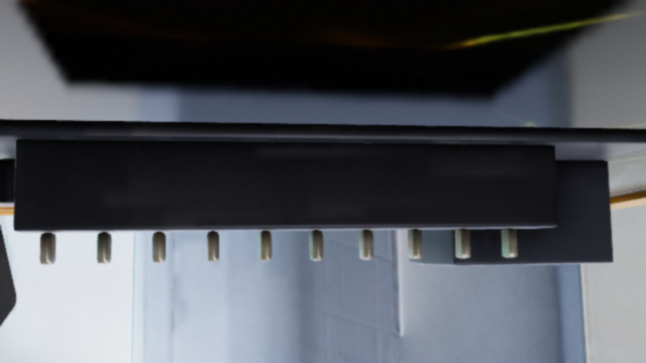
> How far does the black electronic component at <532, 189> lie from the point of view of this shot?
0.073 m.
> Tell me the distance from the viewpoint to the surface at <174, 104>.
0.095 m.
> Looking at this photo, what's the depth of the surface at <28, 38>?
0.069 m.
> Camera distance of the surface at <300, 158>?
0.069 m.
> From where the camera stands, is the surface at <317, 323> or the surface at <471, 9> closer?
The surface at <471, 9>.
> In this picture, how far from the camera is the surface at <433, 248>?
0.091 m.
